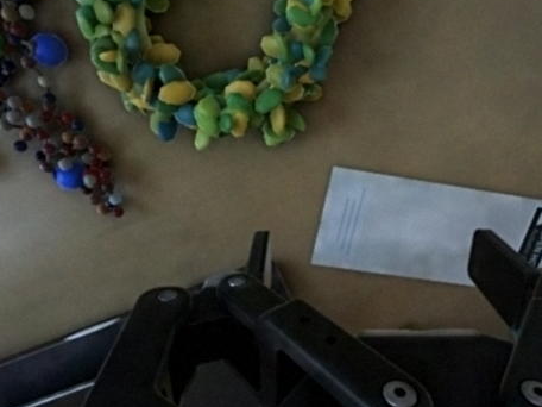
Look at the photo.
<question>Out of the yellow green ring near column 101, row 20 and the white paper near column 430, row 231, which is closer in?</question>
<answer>The yellow green ring</answer>
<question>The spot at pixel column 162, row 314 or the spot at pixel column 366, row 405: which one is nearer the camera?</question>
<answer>The spot at pixel column 366, row 405</answer>
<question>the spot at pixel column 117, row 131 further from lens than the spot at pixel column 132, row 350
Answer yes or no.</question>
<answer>Yes</answer>
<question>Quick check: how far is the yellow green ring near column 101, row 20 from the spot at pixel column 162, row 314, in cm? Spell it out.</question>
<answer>Twenty-two centimetres</answer>
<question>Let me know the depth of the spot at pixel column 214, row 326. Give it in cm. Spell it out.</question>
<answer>Eleven centimetres</answer>
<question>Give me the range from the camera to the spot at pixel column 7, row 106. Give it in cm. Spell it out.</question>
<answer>Thirty centimetres</answer>
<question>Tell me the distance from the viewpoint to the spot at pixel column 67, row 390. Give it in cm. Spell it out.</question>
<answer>Thirty centimetres</answer>
